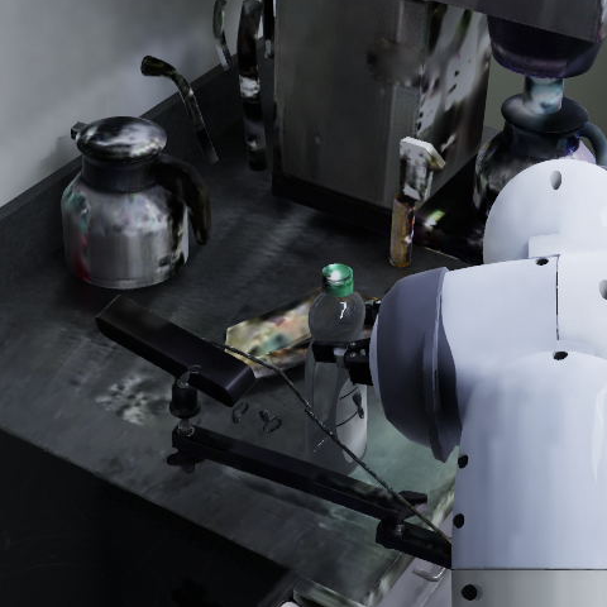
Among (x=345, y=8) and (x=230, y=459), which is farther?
(x=345, y=8)

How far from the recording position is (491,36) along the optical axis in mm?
1706

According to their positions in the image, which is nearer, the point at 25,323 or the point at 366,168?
the point at 25,323

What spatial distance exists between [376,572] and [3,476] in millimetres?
410

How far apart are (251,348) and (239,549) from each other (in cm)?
31.7

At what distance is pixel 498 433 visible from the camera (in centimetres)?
66.2

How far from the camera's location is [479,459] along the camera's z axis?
0.667 meters

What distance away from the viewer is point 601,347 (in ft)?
2.389

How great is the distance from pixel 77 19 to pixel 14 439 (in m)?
0.558

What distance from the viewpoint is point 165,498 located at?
144.6 cm

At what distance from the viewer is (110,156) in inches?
65.65

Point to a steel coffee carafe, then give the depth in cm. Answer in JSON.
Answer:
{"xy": [134, 243], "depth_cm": 171.0}

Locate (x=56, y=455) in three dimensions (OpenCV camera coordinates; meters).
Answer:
(-0.268, 0.165, 1.486)

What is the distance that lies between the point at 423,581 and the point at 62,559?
1.410 feet

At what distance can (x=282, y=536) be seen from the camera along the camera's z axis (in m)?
1.408

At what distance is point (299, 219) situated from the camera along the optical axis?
1.898 m

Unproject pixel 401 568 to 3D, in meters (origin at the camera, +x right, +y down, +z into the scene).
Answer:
(0.100, 0.271, 1.410)

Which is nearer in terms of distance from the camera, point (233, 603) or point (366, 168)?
point (233, 603)
